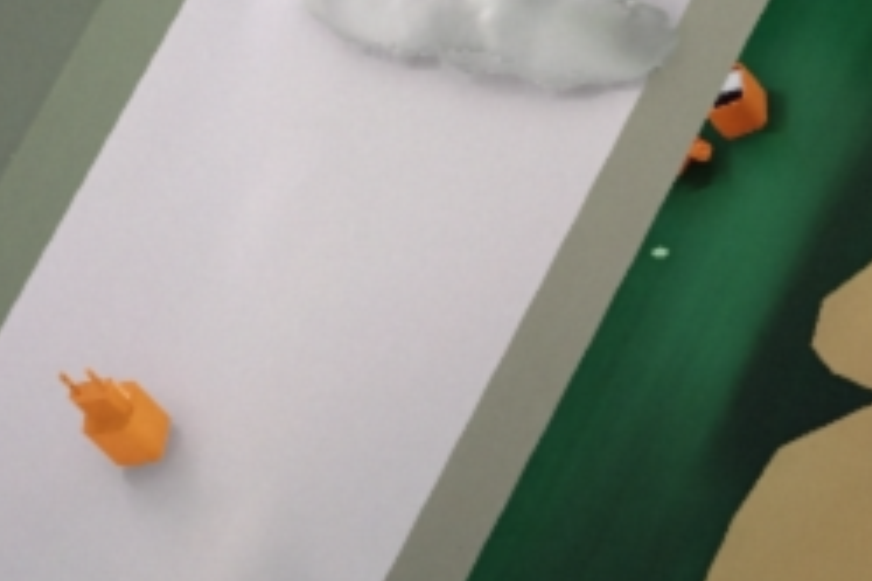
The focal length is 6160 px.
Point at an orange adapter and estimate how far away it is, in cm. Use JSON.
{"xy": [117, 432], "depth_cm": 343.3}
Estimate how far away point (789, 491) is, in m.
3.707
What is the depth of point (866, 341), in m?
3.744
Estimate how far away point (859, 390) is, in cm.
386.2
